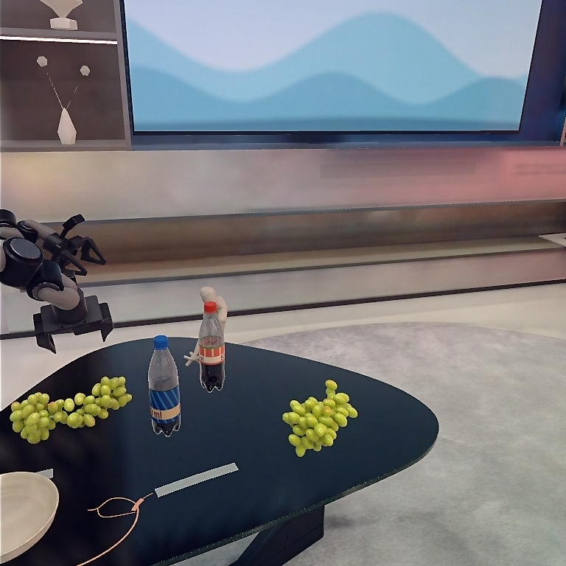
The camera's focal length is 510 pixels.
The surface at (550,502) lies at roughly 148 cm from the camera.
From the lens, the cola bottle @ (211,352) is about 125 cm away.
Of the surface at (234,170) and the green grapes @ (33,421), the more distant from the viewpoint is the surface at (234,170).
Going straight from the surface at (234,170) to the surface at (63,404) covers 148 cm.
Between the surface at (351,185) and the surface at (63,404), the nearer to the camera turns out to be the surface at (63,404).
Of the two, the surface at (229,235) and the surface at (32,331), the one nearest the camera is the surface at (32,331).
